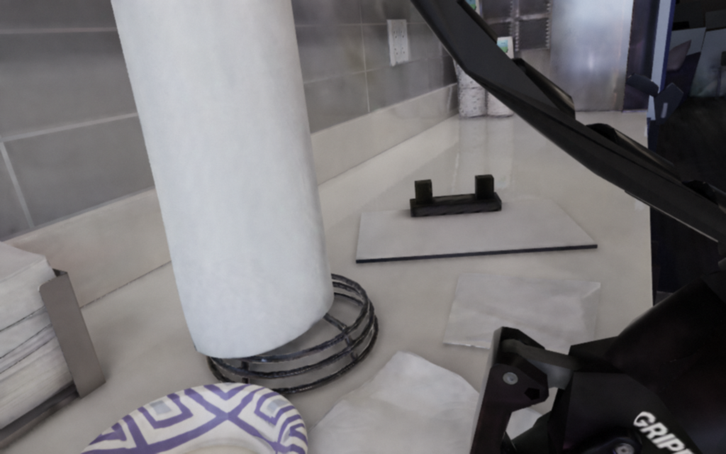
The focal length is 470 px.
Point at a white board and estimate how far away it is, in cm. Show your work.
Location: (422, 235)
Endpoints: (360, 223), (562, 210)
Size in pixels = √((562 − 360)² + (223 − 210)²) = 202 px
Actual size ≈ 30.3 cm
Distance = focal length × actual size / size in pixels = 470 × 30.3 / 202 = 70.5 cm
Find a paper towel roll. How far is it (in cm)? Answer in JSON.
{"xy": [221, 126], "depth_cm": 31.8}
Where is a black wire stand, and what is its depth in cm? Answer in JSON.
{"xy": [286, 374], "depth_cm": 37.8}
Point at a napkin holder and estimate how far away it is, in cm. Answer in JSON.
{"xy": [84, 383], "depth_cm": 40.3}
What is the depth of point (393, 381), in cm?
38.1
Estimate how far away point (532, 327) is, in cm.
43.5
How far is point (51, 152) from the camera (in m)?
0.530
